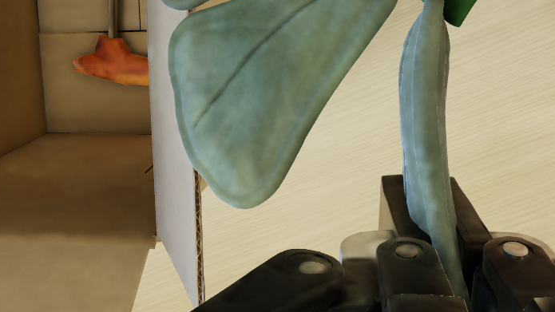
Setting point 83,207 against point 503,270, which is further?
point 83,207

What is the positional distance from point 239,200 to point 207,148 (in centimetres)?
1.9

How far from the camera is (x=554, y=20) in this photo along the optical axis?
0.582m

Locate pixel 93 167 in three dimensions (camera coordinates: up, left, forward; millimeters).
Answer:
(-9, 150, 556)

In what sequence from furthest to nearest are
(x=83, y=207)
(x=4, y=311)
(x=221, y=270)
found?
(x=221, y=270), (x=83, y=207), (x=4, y=311)

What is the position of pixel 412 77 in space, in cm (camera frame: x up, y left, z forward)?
(1.6, -2.8, 14.3)

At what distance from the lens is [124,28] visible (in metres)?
0.639

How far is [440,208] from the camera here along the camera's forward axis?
0.133m

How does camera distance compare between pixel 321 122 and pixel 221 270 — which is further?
pixel 221 270

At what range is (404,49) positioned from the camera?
15.2 centimetres

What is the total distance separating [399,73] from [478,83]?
0.479m

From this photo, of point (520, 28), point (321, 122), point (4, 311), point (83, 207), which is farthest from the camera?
point (321, 122)

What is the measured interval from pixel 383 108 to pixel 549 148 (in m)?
0.149

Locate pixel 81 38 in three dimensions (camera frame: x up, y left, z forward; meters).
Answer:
(0.111, 0.186, 0.644)

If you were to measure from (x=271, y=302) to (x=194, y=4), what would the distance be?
11.4cm

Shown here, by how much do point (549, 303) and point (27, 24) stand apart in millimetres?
612

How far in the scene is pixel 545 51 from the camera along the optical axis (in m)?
0.589

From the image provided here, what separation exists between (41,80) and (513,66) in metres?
0.438

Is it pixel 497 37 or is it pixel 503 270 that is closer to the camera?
pixel 503 270

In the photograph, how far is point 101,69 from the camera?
629 millimetres

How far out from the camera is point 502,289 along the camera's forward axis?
0.117 meters

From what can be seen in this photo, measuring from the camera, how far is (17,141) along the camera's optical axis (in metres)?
0.623

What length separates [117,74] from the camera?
62.9 cm
